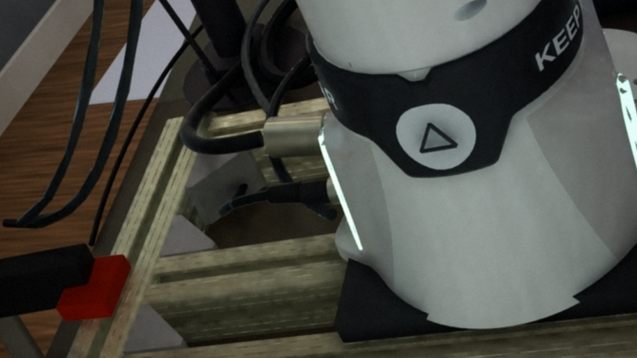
Less than 5 meters between the lens and the spot at pixel column 61, row 155?
1. No
2. Yes
2.

Is the separation between the spot at pixel column 171, row 342 and the camera under 1 meter?
1. Yes
2. No
1.

How far is the spot at pixel column 571, row 337 from me, looking through this camera?
1. 0.561 meters
2. 0.983 meters
1.

camera to the spot at pixel column 227, row 13 distance pls
1. 3.144 meters
2. 1.648 meters
3. 6.001 meters
4. 0.863 meters
4.

For this image, determine the depth of the spot at pixel column 271, row 25.
1. 1.344 meters
2. 0.894 meters
2.

How far away from the viewer does the spot at pixel column 437, row 348 sit?
1. 0.266 meters
2. 0.584 meters
2.

